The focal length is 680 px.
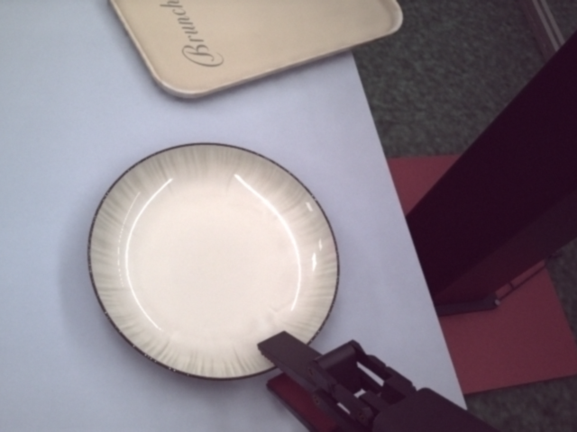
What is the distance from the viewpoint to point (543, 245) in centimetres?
101.0

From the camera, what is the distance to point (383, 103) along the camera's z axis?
1.454 meters

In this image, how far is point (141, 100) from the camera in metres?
0.564

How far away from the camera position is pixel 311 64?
632 millimetres

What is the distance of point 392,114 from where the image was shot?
1.445 m

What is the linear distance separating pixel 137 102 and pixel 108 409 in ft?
0.826

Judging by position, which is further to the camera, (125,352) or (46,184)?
(46,184)

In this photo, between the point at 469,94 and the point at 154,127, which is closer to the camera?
the point at 154,127

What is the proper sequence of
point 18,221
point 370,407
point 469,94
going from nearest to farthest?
point 370,407 → point 18,221 → point 469,94

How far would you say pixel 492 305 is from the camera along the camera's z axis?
1244 mm

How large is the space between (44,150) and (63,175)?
0.026m

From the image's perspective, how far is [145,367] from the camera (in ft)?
1.529

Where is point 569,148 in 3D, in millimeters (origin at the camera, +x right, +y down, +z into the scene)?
(332, -81, 812)

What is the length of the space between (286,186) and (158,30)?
0.634ft

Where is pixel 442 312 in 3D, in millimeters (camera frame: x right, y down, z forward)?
(272, 172, 1210)

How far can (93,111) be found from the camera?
21.54 inches

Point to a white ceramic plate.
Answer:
(174, 220)

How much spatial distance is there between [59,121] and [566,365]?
3.427ft
